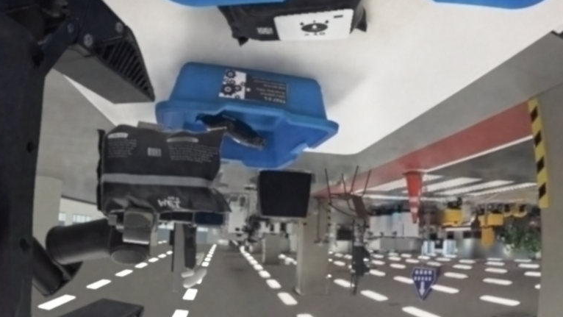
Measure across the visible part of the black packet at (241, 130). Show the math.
Actual size ≈ 12.0 cm
Edge pixels: (202, 115), (266, 141)
Apparent size = √((266 − 202)² + (141 − 115)²) = 69 px
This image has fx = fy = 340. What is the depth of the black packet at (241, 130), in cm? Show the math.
Distance = focal length × actual size ÷ apparent size = 340 × 12.0 ÷ 69 = 59.1 cm
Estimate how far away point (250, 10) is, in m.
0.251
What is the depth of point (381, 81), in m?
0.446
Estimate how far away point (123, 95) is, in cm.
15.4
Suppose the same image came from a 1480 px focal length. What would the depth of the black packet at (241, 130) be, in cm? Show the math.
Distance = focal length × actual size ÷ apparent size = 1480 × 12.0 ÷ 69 = 257.4 cm
